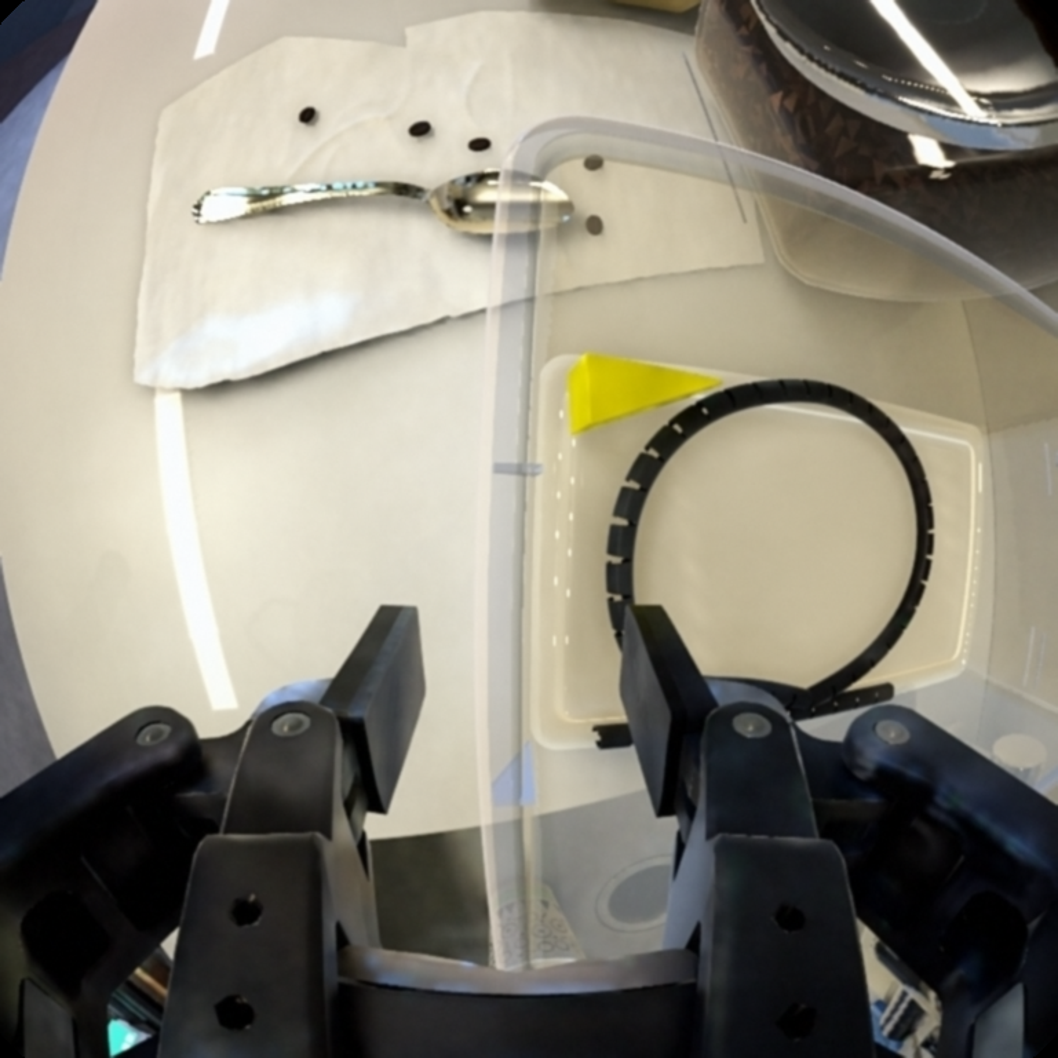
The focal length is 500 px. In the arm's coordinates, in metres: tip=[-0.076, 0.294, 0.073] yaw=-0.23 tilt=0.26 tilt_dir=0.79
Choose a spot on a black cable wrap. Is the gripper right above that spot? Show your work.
Black cable wrap: at (850, 675)
Where the gripper would land: (493, 575)
Gap right in the picture ≈ 0.168 m
Gap up in the picture ≈ -0.055 m
Picture right, in the arm's axes = (cos(yaw), sin(yaw)) = (cos(-0.23), sin(-0.23)) = (0.974, -0.228)
Picture up, in the arm's axes = (-sin(yaw), cos(yaw)) = (0.228, 0.974)
Move = gap right × picture right + gap up × picture up = 0.168 × (0.974, -0.228) + (-0.055) × (0.228, 0.974) = (0.151, -0.092) m
Target = tip + move = (-0.076, 0.294) + (0.151, -0.092) = (0.075, 0.202) m
Distance to move = √(0.151² + (-0.092)²) = 0.177 m
Lined up (within 0.02 m)? 0.177 ≥ 0.02, so no
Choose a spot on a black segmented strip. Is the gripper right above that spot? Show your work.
Black segmented strip: at (883, 695)
Where the gripper would land: (493, 575)
Gap right in the picture ≈ 0.197 m
Gap up in the picture ≈ -0.071 m
Picture right, in the arm's axes = (cos(yaw), sin(yaw)) = (cos(-0.23), sin(-0.23)) = (0.974, -0.228)
Picture up, in the arm's axes = (-sin(yaw), cos(yaw)) = (0.228, 0.974)
Move = gap right × picture right + gap up × picture up = 0.197 × (0.974, -0.228) + (-0.071) × (0.228, 0.974) = (0.176, -0.114) m
Target = tip + move = (-0.076, 0.294) + (0.176, -0.114) = (0.100, 0.180) m
Distance to move = √(0.176² + (-0.114)²) = 0.210 m
Lined up (within 0.02 m)? 0.210 ≥ 0.02, so no
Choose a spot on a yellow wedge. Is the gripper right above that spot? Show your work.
Yellow wedge: at (605, 393)
Where the gripper would land: (493, 575)
Gap right in the picture ≈ 0.033 m
Gap up in the picture ≈ 0.063 m
Picture right, in the arm's axes = (cos(yaw), sin(yaw)) = (cos(-0.23), sin(-0.23)) = (0.974, -0.228)
Picture up, in the arm's axes = (-sin(yaw), cos(yaw)) = (0.228, 0.974)
Move = gap right × picture right + gap up × picture up = 0.033 × (0.974, -0.228) + 0.063 × (0.228, 0.974) = (0.047, 0.054) m
Target = tip + move = (-0.076, 0.294) + (0.047, 0.054) = (-0.029, 0.348) m
Distance to move = √(0.047² + 0.054²) = 0.072 m
Lined up (within 0.02 m)? 0.072 ≥ 0.02, so no
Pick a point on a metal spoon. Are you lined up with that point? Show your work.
Metal spoon: at (467, 192)
Where the gripper would land: (493, 575)
Gap right in the picture ≈ -0.013 m
Gap up in the picture ≈ 0.159 m
Picture right, in the arm's axes = (cos(yaw), sin(yaw)) = (cos(-0.23), sin(-0.23)) = (0.974, -0.228)
Picture up, in the arm's axes = (-sin(yaw), cos(yaw)) = (0.228, 0.974)
Move = gap right × picture right + gap up × picture up = -0.013 × (0.974, -0.228) + 0.159 × (0.228, 0.974) = (0.024, 0.158) m
Target = tip + move = (-0.076, 0.294) + (0.024, 0.158) = (-0.052, 0.452) m
Distance to move = √(0.024² + 0.158²) = 0.160 m
Lined up (within 0.02 m)? 0.160 ≥ 0.02, so no
